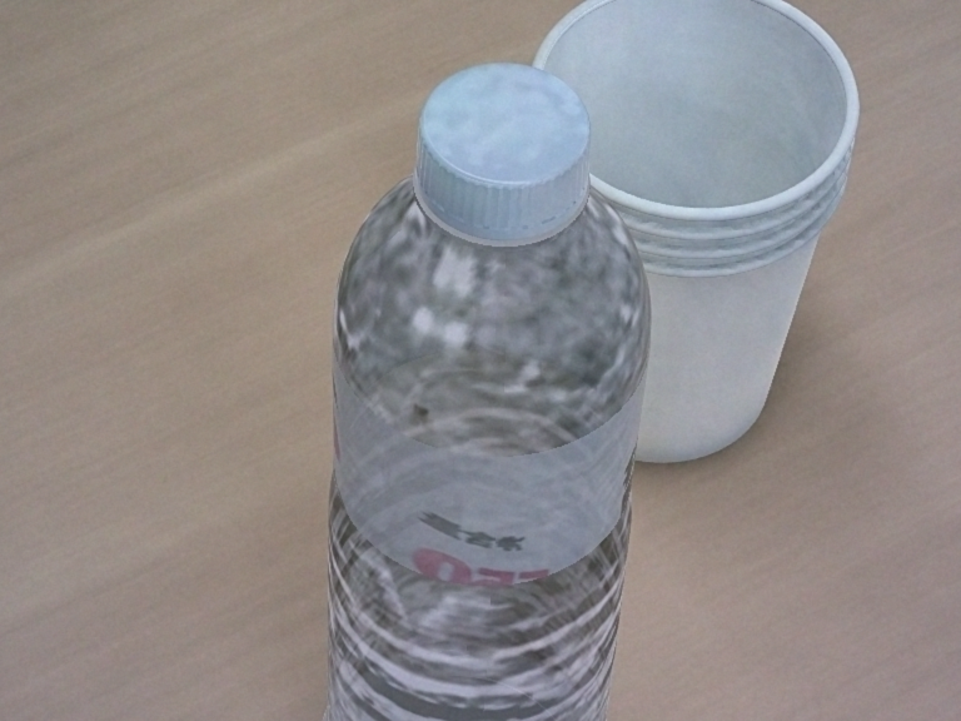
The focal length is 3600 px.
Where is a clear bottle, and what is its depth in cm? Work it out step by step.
Position in the image: (461, 346)
Endpoints: (333, 439), (636, 446)
Size in pixels = √((636 - 333)² + (446 - 439)²) = 303 px
Physical size ≈ 5.9 cm
Depth = focal length · physical size / size in pixels = 3600 · 5.9 / 303 = 70.1 cm
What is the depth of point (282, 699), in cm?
82.1
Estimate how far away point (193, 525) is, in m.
0.851
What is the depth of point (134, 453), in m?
0.864
